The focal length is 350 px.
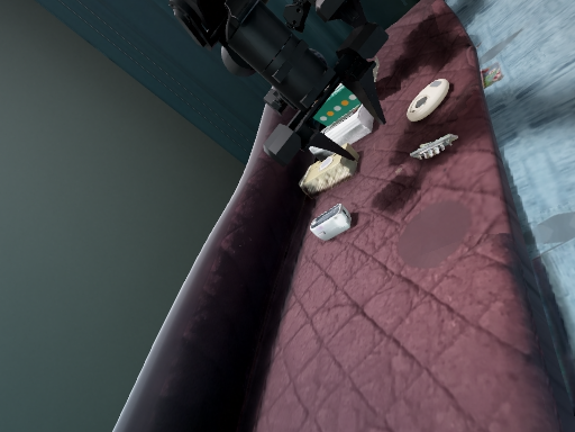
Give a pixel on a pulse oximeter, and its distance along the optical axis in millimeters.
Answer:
(338,217), 477 millimeters

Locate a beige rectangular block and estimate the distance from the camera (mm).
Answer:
(336, 172), 588 mm

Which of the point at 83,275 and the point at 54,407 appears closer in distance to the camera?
the point at 54,407

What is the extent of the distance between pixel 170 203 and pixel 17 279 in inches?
26.16

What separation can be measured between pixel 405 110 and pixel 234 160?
1571 mm

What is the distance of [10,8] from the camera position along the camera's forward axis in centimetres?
153.5

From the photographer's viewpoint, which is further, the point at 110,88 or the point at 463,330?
the point at 110,88

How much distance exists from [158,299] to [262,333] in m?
1.091

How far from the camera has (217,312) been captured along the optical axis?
17.06 inches

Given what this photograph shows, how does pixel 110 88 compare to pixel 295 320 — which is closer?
pixel 295 320

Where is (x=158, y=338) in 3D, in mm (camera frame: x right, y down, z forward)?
(-168, 159, 453)

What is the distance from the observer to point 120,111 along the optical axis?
168.8 centimetres

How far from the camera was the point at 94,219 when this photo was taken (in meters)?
1.402

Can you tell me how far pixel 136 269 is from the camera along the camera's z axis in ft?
4.689

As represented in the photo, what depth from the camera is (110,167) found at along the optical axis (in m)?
1.538

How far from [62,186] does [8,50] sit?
644mm

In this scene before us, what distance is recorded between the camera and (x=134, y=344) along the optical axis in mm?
1310

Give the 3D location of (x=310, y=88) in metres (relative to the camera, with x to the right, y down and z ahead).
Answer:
(0.025, -0.141, 0.384)

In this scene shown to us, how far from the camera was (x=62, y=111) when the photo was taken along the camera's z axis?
1497 millimetres
